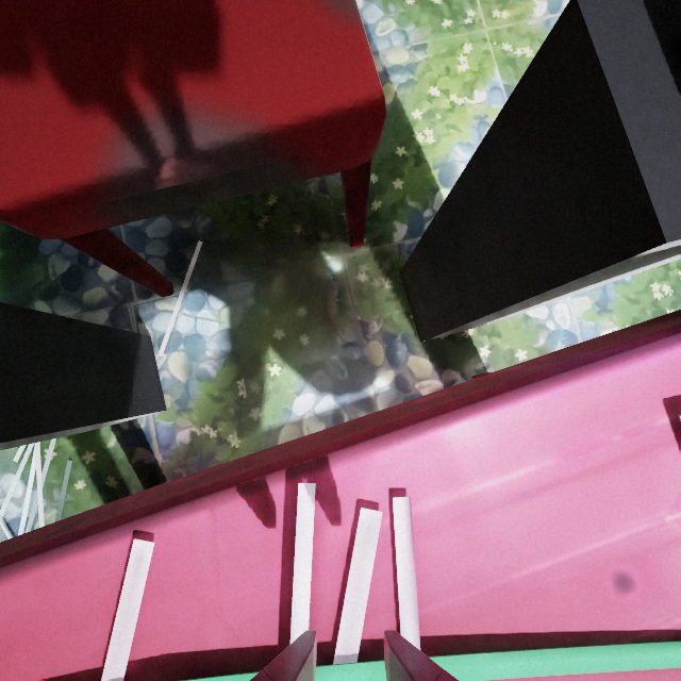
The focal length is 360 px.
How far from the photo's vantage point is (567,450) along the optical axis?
160 millimetres

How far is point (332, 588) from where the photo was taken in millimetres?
152

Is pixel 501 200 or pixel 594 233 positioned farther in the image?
pixel 501 200

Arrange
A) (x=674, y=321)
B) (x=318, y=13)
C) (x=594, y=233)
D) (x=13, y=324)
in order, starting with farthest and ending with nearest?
(x=13, y=324)
(x=318, y=13)
(x=594, y=233)
(x=674, y=321)

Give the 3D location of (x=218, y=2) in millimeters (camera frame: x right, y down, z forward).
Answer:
(-117, -325, 343)

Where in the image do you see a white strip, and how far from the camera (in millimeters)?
[346, 629], 149 millimeters

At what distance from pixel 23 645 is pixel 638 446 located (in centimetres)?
27.8

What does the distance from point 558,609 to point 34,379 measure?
18.91 inches

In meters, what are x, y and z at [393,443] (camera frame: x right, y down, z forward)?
(0.023, 0.046, 0.159)

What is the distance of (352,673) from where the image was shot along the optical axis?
0.477ft

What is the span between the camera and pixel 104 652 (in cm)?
14.8

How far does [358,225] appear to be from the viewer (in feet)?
1.90

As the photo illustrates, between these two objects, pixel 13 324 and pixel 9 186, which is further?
pixel 13 324

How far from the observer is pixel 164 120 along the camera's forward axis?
330 millimetres

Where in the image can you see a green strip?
(544, 660)

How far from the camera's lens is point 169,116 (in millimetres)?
331

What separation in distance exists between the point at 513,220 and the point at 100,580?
1.122ft

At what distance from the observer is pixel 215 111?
0.33 m

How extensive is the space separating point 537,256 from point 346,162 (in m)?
0.20
